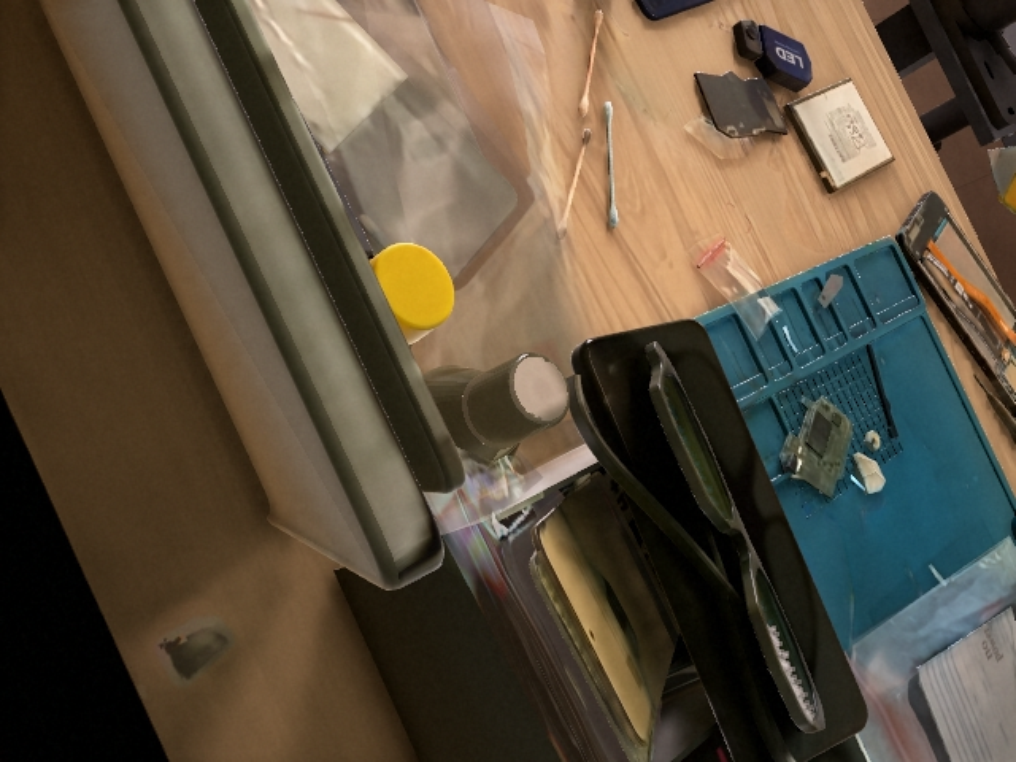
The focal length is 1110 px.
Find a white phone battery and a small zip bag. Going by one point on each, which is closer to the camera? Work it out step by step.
White phone battery: pixel (840, 137), depth ≈ 68.8 cm
Small zip bag: pixel (718, 267), depth ≈ 58.0 cm
Depths: 58.0 < 68.8
Closer to the camera: small zip bag
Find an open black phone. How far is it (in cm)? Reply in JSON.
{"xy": [981, 332], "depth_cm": 72.1}
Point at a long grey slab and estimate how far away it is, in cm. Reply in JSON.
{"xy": [170, 119], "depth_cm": 23.4}
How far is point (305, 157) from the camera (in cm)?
24.4
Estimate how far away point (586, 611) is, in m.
0.34
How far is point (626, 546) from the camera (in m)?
0.43
